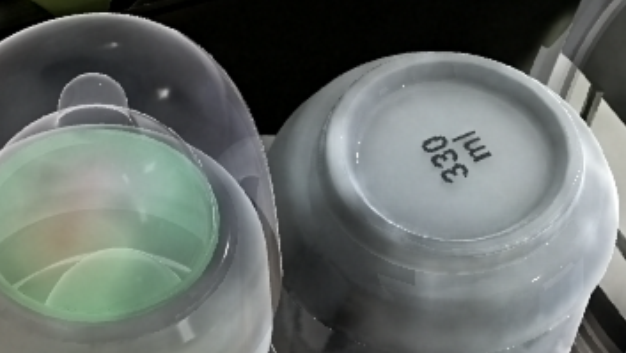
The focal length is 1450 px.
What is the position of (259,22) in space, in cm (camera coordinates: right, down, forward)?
(-1.2, -3.6, 33.7)

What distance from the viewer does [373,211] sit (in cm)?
29.9

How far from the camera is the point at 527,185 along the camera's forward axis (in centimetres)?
31.1

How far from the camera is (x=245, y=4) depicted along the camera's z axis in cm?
33.0

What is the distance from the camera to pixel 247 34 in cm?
33.9

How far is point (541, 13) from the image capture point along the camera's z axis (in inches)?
15.37

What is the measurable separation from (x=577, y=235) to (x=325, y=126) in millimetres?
58

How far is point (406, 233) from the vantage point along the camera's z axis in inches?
11.66

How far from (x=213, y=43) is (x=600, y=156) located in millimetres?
92

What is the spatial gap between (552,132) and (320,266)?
0.201ft

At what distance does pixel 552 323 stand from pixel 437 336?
2.6cm

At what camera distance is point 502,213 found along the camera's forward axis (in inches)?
12.04

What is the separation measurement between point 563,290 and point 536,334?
11 mm

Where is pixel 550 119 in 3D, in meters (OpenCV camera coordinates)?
(0.052, -0.013, 0.320)

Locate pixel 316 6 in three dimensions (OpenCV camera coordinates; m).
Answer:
(0.001, -0.040, 0.343)

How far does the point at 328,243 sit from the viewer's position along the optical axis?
11.84 inches

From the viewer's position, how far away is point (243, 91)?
0.354 m
